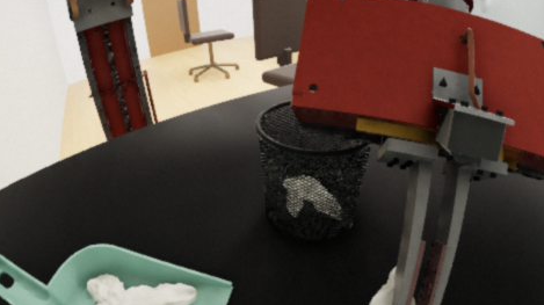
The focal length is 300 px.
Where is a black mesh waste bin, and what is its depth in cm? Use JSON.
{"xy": [299, 234], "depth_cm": 24.0}
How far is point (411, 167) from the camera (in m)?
0.148
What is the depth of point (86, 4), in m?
0.465
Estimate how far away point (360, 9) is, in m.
0.129
